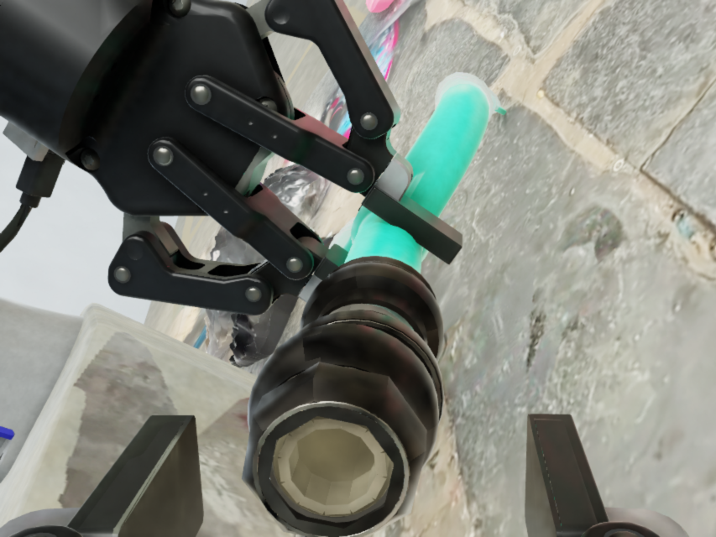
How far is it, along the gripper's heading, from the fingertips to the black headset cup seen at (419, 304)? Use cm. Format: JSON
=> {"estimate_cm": 5.8}
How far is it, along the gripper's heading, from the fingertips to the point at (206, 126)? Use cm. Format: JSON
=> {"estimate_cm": 13.9}
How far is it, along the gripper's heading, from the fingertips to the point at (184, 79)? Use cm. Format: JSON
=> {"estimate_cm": 13.9}
